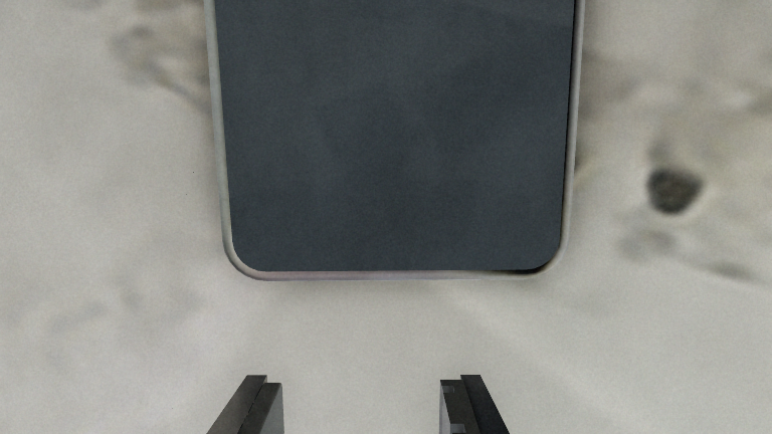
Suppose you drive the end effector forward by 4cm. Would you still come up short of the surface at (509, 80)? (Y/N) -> N
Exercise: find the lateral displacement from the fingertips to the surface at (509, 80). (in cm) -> Looks like 3.0cm right.
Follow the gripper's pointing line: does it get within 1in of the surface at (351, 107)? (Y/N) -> N
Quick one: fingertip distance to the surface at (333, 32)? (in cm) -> Approximately 7.4cm.
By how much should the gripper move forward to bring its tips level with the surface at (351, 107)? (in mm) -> Looks like 24mm.
